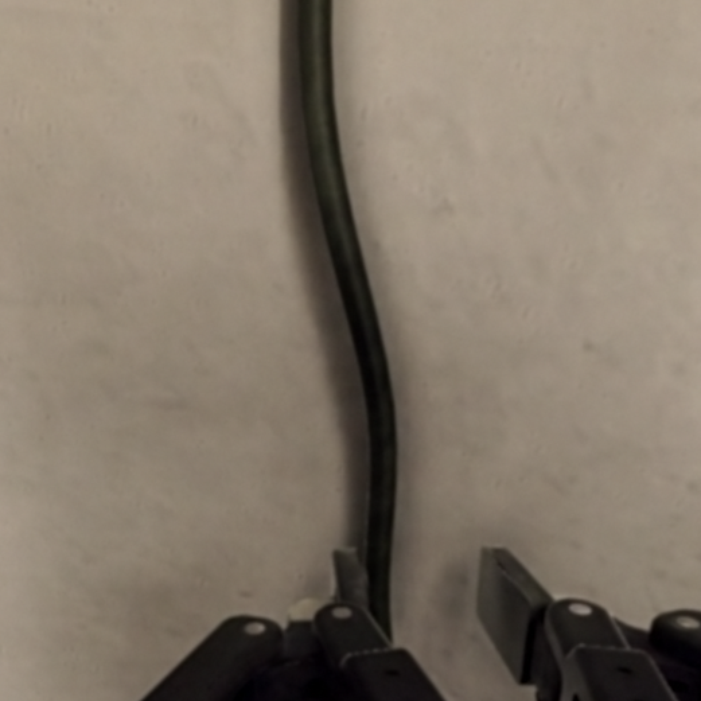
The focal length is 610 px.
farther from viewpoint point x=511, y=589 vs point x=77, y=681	point x=77, y=681
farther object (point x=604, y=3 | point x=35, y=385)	point x=35, y=385
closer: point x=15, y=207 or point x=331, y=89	point x=331, y=89
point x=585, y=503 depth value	0.18 m
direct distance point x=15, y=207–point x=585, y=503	0.20 m
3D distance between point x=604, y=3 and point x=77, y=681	0.27 m
